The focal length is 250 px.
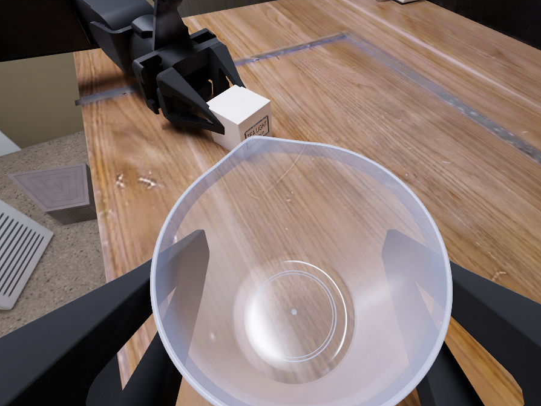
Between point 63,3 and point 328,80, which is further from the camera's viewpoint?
point 328,80

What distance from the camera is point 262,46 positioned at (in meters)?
0.45

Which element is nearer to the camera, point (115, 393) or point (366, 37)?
point (366, 37)

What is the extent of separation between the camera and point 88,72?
1.373 feet

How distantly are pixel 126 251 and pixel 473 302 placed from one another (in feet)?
0.84

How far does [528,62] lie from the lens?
0.39 metres

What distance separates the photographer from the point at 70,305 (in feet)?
0.18

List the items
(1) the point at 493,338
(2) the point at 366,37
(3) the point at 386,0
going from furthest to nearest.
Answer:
1. (3) the point at 386,0
2. (2) the point at 366,37
3. (1) the point at 493,338

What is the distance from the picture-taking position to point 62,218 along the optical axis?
1273 mm

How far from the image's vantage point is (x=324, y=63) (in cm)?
41.1

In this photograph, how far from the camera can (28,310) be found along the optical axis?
1.10 m

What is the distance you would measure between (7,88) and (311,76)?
1.76 metres

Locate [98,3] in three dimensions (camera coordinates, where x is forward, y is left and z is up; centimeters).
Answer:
(29.3, 18.5, 22.1)

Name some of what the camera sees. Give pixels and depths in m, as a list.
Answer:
- clear measuring cup [291,250]: 0.155 m

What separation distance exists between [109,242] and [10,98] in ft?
5.84

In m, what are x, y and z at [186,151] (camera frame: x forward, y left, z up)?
(0.309, 0.095, 0.062)

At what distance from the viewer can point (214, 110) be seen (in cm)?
26.8

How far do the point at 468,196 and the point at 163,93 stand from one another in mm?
338
